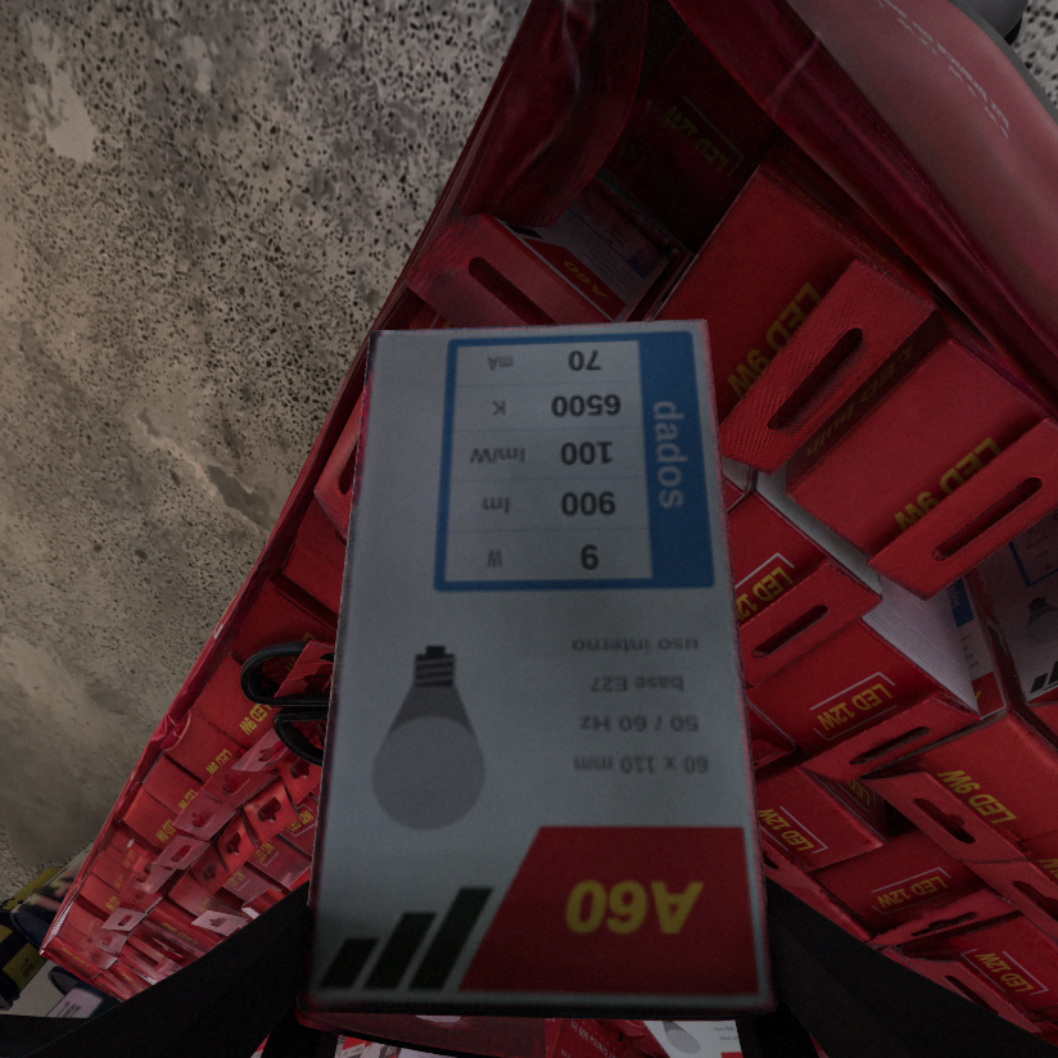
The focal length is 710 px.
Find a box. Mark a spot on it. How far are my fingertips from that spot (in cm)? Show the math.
Where the fingertips would meet: pixel (534, 894), depth ~ 11.2 cm
Box: pixel (476, 753), depth ~ 9.8 cm
Ahead = object depth - fingertip depth = 9.8 - 11.2 = -1.4 cm
Right of the fingertips ~ -0.8 cm
Down from the fingertips ~ -2.5 cm
Distance = sqrt(ahead**2 + right**2 + down**2) = sqrt((-1.4)**2 + (-0.8)**2 + (-2.5)**2) = 3.0 cm
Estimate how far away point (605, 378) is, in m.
0.119
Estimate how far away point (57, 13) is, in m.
1.160
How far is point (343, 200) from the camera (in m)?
1.170
